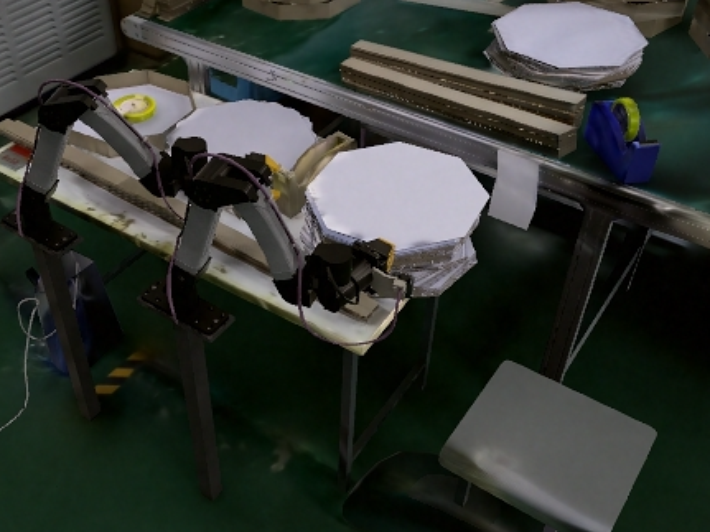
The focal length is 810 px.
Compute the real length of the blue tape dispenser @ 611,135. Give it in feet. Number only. 0.7
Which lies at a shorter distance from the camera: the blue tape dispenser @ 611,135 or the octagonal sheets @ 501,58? blue tape dispenser
